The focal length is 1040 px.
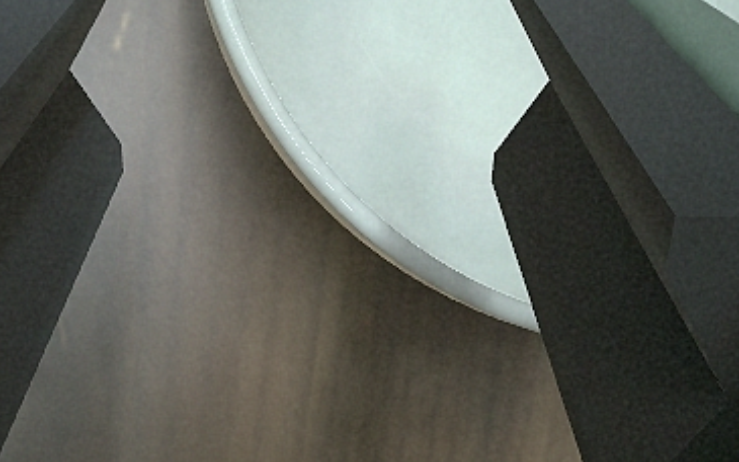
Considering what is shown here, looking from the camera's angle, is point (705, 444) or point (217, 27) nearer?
point (705, 444)

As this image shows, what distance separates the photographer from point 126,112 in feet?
0.659

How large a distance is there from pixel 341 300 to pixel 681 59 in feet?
0.471

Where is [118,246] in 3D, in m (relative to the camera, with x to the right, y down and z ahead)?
(-0.049, 0.003, 0.200)

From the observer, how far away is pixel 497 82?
0.689 feet

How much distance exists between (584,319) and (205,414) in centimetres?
14.2

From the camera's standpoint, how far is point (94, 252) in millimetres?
199

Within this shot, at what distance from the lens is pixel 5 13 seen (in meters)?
0.076

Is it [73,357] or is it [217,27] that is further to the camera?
[73,357]

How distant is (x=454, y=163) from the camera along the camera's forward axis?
20.5 cm

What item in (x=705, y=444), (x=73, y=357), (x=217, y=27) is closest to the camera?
(x=705, y=444)

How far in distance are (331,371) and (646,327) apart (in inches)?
5.82

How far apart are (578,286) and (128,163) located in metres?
0.141

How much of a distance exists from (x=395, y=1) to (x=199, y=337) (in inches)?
3.03

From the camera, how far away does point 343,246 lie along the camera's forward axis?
0.210 metres

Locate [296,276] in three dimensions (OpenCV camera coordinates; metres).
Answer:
(-0.015, 0.009, 0.208)

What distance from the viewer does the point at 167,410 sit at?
0.201m

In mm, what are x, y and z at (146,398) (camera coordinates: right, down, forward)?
(-43, 32, 200)

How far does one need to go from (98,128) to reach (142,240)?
4.18 inches

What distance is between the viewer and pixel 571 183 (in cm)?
8.4

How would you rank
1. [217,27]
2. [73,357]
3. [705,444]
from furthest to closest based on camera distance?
[73,357] > [217,27] > [705,444]

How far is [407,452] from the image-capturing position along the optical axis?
212mm
